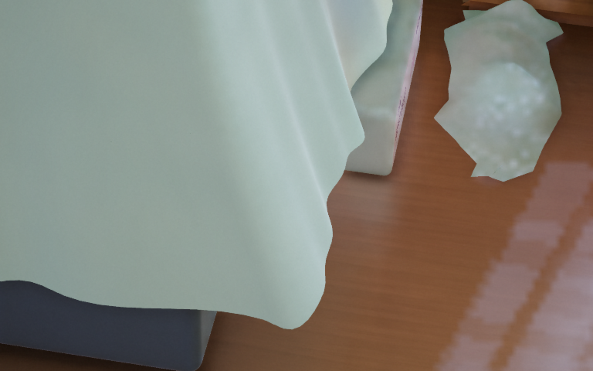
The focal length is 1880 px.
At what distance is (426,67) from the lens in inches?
51.19

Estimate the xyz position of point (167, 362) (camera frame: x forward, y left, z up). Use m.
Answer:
(1.072, 0.074, -0.100)

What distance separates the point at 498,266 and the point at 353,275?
0.296 feet

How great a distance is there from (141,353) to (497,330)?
21.4 cm

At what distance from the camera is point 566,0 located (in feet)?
4.374

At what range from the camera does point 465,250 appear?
3.841 ft

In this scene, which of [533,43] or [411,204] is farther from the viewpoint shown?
[533,43]

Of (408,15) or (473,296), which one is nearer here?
(473,296)

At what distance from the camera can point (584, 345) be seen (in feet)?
3.657

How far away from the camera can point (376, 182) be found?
1.214 metres

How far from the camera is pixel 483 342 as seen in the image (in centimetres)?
111.5

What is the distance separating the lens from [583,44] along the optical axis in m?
1.323

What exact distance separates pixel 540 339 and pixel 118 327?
0.826ft

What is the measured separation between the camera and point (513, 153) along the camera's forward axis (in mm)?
1229

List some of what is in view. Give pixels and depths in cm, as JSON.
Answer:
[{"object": "crumpled tissue", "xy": [504, 144], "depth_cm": 123.4}]

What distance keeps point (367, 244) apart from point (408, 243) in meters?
0.026

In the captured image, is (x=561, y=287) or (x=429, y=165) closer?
(x=561, y=287)

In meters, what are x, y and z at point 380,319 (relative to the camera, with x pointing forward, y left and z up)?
(1.126, -0.050, -0.080)
